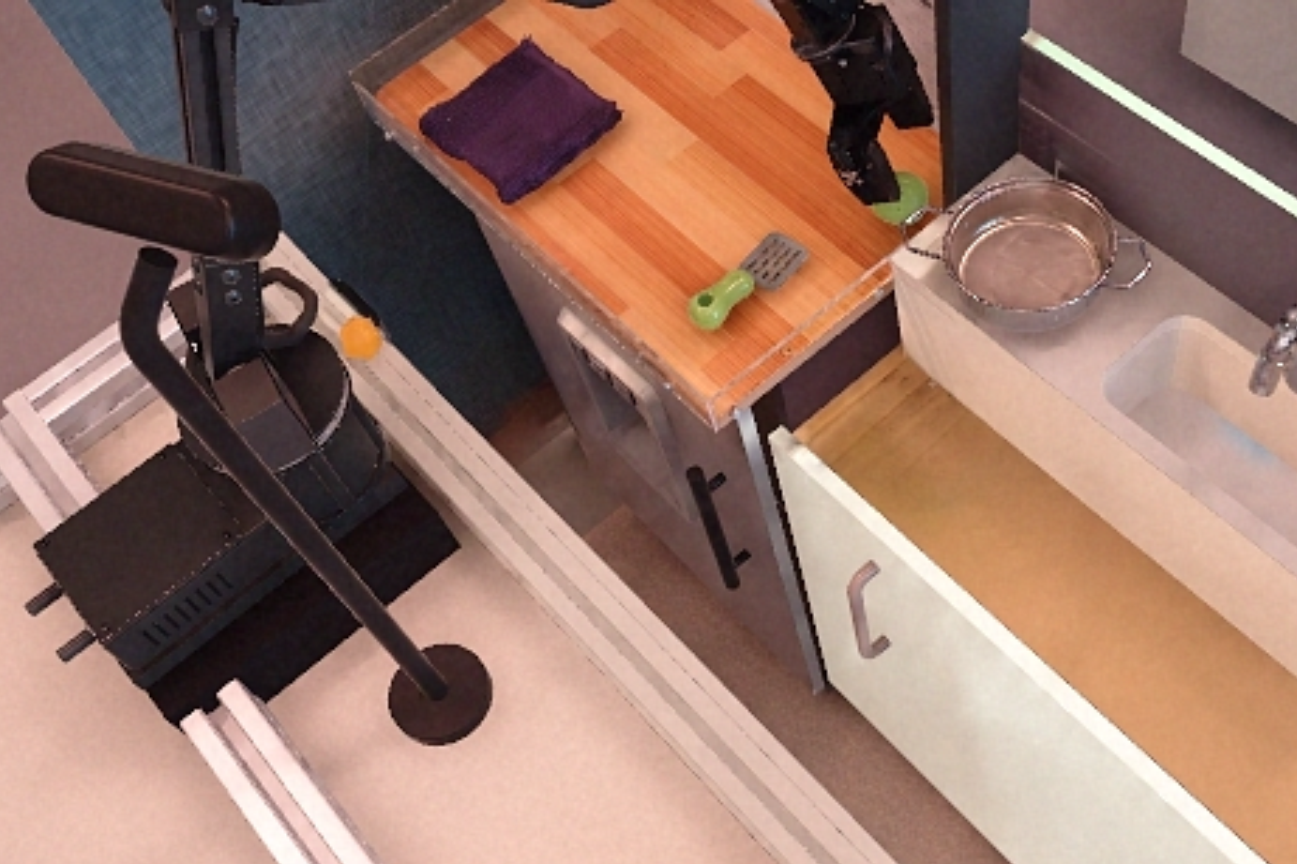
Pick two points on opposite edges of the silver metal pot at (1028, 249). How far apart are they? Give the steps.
Real size ≈ 9.8 cm
Opposite edges: (967, 307), (1082, 188)
Size in the image = √((1082 − 967)² + (307 − 188)²) = 165 px
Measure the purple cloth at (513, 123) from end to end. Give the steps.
Real size ≈ 9.8 cm
Opposite edges: (467, 161), (573, 75)
Size in the image = √((573 − 467)² + (161 − 75)²) = 136 px
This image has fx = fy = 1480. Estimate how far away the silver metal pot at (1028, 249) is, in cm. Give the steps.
Distance = focal length × real size ÷ size in the image = 1480 × 9.8 ÷ 165 = 87.9 cm
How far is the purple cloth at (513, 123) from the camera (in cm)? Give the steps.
Distance = focal length × real size ÷ size in the image = 1480 × 9.8 ÷ 136 = 106.6 cm
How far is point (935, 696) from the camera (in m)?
1.046
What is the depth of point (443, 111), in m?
1.013
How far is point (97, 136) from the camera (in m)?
1.835
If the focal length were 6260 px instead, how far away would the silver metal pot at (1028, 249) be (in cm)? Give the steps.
Distance = focal length × real size ÷ size in the image = 6260 × 9.8 ÷ 165 = 371.8 cm
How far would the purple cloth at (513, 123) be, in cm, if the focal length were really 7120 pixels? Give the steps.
Distance = focal length × real size ÷ size in the image = 7120 × 9.8 ÷ 136 = 513.1 cm
